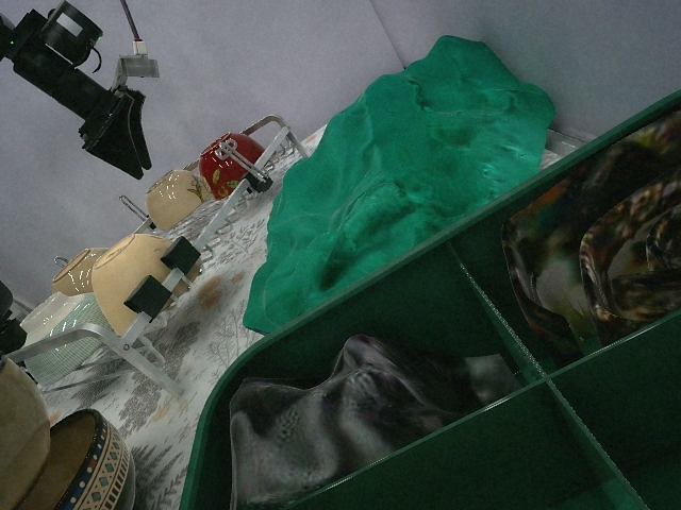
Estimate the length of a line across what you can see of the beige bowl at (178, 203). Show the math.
Real span ≈ 7.6 cm
Opposite edges: (160, 178), (188, 215)
Span in pixels = √((188 - 160)² + (215 - 178)²) = 46 px
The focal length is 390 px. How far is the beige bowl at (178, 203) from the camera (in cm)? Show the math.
Distance from the camera = focal length × real span / span in pixels = 390 × 7.6 / 46 = 64.4 cm
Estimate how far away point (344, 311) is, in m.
0.17
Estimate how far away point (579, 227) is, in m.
0.15
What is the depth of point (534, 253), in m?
0.16
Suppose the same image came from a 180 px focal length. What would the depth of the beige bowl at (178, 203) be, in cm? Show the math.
Distance from the camera = focal length × real span / span in pixels = 180 × 7.6 / 46 = 29.7 cm
